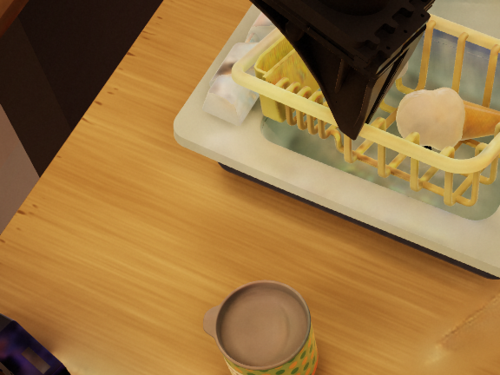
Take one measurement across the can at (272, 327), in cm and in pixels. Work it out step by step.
Physical span ≈ 7.1 cm
Edges: (203, 327), (312, 327)
Span in pixels = 312 - 203 = 109 px
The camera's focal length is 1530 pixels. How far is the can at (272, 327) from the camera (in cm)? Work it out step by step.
Depth = focal length · physical span / span in pixels = 1530 · 7.1 / 109 = 99.7 cm
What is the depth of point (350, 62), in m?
0.891
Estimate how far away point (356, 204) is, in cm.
99.6
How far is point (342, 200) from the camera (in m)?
0.998
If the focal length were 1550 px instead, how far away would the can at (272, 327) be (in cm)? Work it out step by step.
Depth = focal length · physical span / span in pixels = 1550 · 7.1 / 109 = 101.0 cm
